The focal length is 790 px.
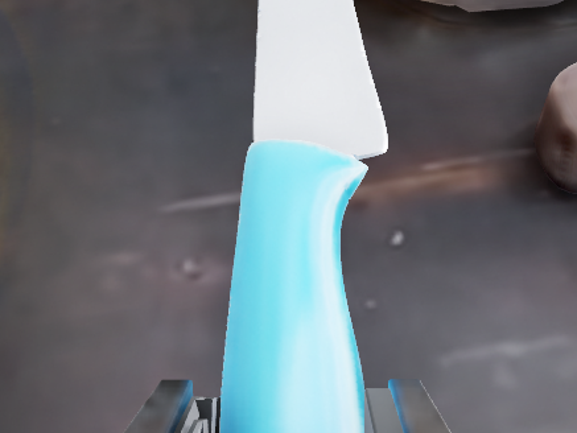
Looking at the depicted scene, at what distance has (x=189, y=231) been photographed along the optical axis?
0.675 ft

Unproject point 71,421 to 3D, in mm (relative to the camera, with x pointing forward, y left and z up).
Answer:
(179, 48, -46)

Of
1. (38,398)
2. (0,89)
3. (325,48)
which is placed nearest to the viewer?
(325,48)

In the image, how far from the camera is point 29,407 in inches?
7.13

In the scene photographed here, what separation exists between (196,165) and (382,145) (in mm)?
94

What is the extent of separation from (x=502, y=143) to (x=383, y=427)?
15.2 cm

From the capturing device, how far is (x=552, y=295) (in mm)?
194

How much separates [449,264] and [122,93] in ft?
0.352

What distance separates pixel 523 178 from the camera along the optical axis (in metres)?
0.213

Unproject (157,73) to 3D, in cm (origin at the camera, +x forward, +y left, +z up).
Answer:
(23.7, 3.9, 4.3)

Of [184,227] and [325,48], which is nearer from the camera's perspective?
[325,48]

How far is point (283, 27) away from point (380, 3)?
0.376 ft

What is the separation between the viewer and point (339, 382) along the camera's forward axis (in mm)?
106

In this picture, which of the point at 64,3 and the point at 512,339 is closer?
the point at 512,339

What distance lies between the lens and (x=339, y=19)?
0.150m

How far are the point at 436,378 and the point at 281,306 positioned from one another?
0.280 ft

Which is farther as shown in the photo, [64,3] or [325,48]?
[64,3]

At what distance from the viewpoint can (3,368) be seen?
0.611 feet

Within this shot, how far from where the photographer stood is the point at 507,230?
8.04 inches

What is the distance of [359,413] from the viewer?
4.15 inches

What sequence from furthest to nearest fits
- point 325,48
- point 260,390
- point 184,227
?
point 184,227 → point 325,48 → point 260,390

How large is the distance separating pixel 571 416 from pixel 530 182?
0.064 metres

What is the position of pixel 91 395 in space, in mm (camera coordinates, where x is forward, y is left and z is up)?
(182, 45, -41)
